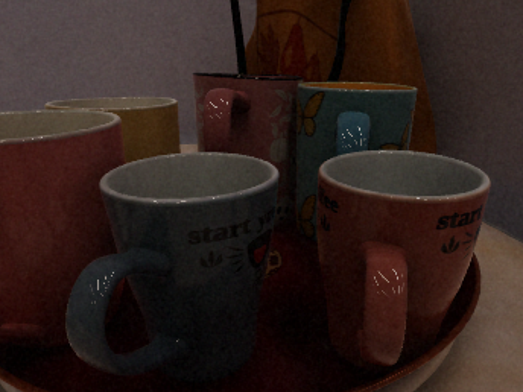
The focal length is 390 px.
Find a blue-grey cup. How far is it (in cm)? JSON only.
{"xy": [218, 271], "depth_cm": 14.1}
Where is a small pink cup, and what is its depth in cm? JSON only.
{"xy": [420, 213], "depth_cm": 13.4}
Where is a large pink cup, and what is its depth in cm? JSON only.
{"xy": [28, 183], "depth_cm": 14.7}
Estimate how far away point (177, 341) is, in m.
0.156
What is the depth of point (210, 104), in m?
0.243
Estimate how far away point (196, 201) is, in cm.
12.7
